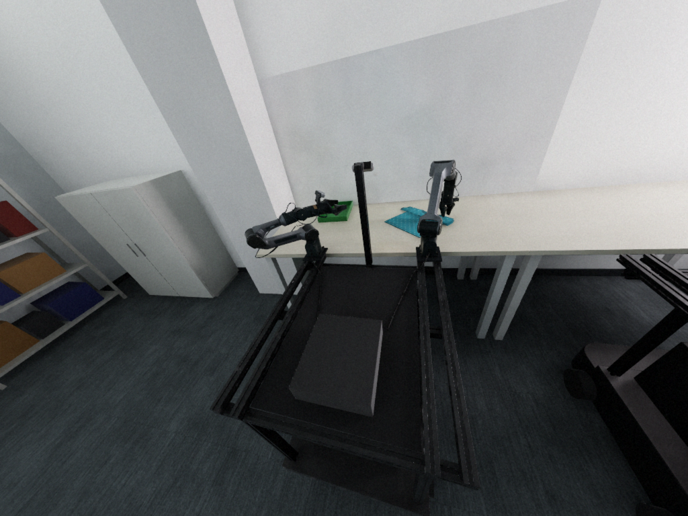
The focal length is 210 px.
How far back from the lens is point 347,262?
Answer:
About 2.16 m.
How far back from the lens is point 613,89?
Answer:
About 1.10 m.
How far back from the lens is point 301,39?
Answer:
About 1.22 m.
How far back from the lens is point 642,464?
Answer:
About 0.82 m.
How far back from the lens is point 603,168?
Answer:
About 1.30 m.
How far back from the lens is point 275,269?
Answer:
About 1.44 m.
